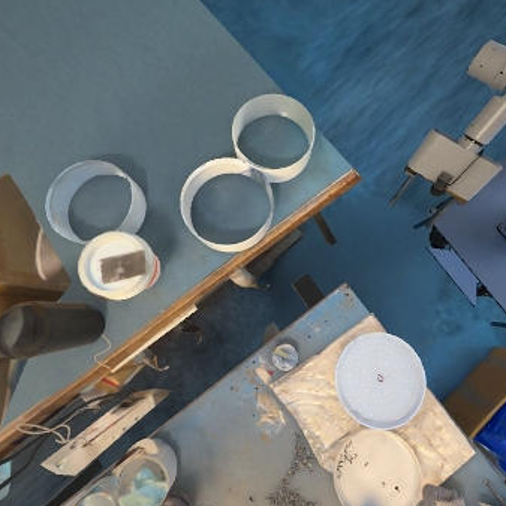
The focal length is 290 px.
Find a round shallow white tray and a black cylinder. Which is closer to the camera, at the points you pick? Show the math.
Round shallow white tray: pixel (383, 398), depth ~ 57.0 cm
Black cylinder: pixel (32, 327), depth ~ 47.2 cm
Compare the depths: 47.2 < 57.0
Closer to the camera: black cylinder
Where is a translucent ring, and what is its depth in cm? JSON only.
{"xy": [53, 208], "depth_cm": 60.0}
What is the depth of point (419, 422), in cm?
57.9
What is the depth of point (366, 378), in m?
0.576
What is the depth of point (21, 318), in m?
0.474
